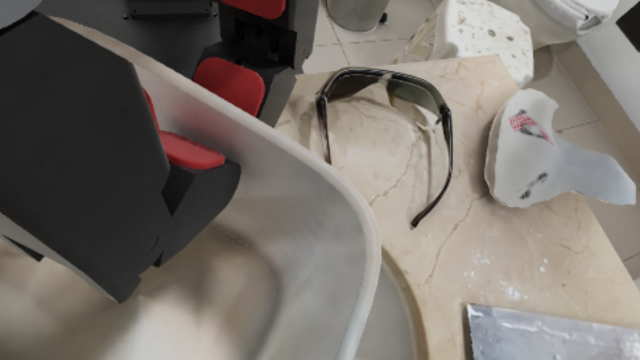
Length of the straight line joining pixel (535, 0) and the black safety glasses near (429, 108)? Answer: About 1354 millimetres.
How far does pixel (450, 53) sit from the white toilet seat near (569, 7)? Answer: About 651 millimetres.
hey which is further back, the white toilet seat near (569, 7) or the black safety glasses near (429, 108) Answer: The white toilet seat.
